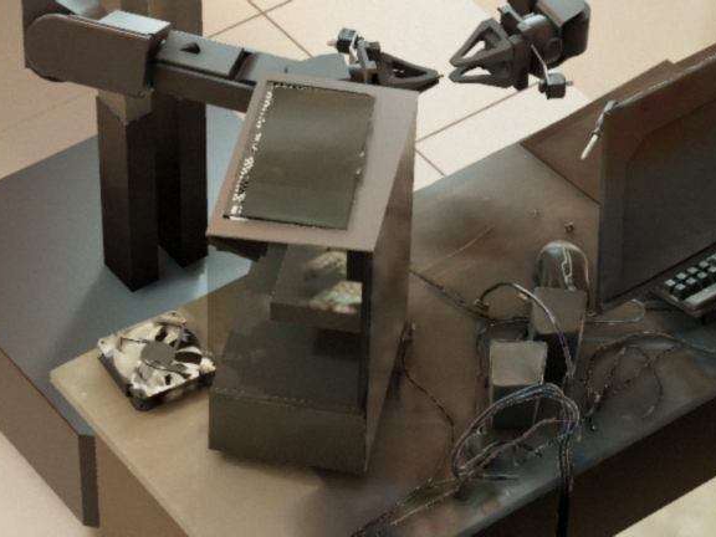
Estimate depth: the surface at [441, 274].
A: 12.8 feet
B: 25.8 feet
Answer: A
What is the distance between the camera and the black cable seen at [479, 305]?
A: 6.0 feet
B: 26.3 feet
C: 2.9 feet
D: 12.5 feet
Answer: D
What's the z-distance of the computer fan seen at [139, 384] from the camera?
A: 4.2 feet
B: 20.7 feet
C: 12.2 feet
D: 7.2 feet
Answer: C
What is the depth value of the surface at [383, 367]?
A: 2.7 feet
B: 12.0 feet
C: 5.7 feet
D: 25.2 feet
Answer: B
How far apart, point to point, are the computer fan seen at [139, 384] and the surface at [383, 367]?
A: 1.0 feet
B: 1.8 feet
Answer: A
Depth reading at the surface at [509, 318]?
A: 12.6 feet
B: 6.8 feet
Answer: A
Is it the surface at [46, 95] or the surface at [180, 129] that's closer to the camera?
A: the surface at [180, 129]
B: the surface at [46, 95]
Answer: A
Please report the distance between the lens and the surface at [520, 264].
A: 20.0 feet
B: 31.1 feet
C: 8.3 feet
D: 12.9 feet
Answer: D
